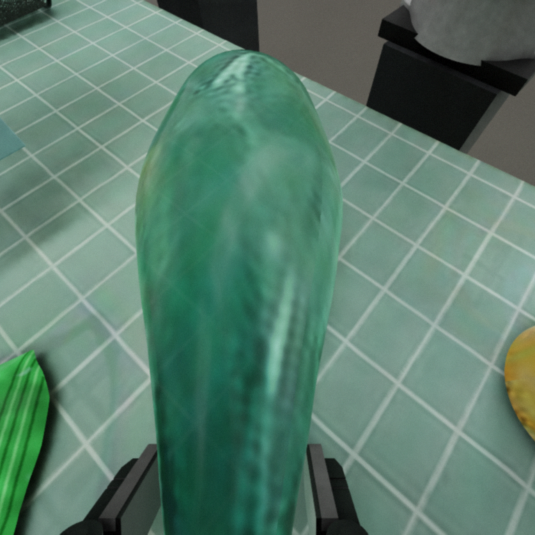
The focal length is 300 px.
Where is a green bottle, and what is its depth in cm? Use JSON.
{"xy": [249, 122], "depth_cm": 10.6}
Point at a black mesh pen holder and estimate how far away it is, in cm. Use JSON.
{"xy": [28, 7], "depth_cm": 35.6}
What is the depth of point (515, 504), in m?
0.153
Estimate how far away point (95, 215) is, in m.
0.236
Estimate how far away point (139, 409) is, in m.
0.173
